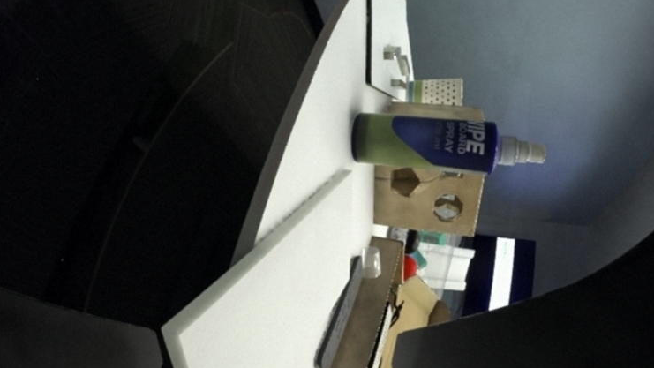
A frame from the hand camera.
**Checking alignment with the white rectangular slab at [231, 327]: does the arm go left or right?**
Left

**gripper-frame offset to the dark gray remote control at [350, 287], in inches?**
Right by 2.7 inches, down by 5.6 inches, forward by 10.1 inches

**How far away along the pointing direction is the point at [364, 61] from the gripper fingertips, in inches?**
12.3 inches

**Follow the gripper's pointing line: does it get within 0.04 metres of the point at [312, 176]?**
Yes

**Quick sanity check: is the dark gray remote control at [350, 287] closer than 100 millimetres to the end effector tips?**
No

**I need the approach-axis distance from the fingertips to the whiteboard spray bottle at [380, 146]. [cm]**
24.8 centimetres

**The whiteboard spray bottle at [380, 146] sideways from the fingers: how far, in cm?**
Right by 8.7 centimetres

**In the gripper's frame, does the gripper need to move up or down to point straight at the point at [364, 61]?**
Up

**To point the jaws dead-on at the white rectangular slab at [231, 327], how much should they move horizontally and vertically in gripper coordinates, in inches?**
Left by 0.9 inches, down by 1.7 inches

